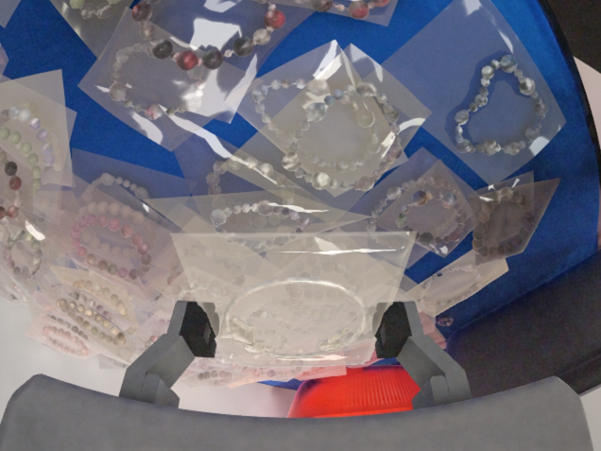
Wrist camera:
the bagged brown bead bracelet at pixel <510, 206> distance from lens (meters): 0.167
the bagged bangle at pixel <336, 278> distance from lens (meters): 0.095
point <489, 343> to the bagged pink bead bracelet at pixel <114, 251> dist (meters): 0.367
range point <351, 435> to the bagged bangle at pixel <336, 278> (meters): 0.047
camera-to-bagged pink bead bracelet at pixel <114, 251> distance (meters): 0.180
